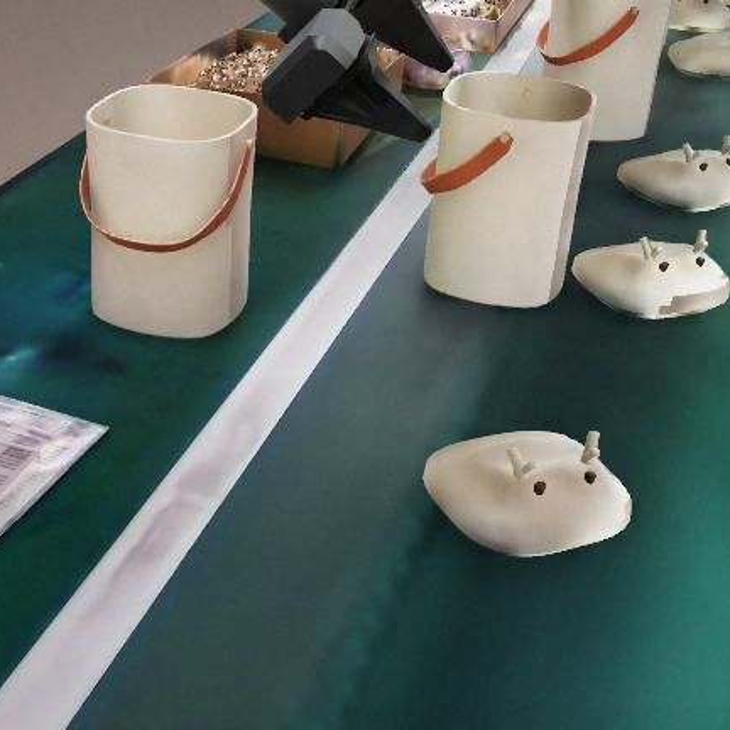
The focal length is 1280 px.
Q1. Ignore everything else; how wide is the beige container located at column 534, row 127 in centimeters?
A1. 12

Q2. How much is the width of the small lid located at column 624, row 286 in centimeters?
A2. 6

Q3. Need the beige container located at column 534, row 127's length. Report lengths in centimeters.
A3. 18

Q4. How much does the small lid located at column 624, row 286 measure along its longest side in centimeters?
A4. 10

